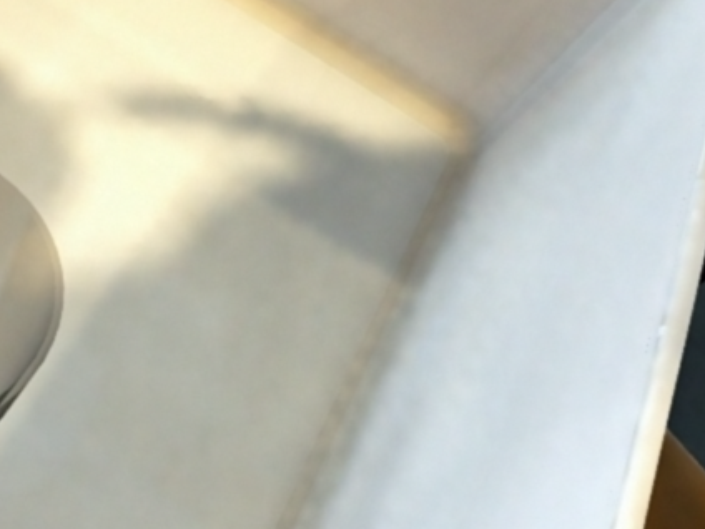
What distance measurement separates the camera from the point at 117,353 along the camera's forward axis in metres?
0.313

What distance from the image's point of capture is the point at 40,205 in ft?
1.070

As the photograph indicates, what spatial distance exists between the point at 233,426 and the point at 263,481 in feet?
0.065

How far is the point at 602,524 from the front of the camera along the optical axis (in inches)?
6.70

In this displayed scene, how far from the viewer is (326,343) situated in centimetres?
34.7

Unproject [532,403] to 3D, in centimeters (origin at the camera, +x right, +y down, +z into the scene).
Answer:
(3.9, 3.0, 22.2)

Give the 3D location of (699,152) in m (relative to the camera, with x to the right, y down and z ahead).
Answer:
(0.075, -0.024, 0.226)

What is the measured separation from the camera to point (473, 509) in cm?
21.6

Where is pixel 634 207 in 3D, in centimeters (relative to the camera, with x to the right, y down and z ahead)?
(6.4, -1.3, 23.9)

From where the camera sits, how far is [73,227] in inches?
12.90

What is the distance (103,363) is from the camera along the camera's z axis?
1.015 ft

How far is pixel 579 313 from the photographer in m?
0.229

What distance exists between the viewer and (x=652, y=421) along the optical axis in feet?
0.585
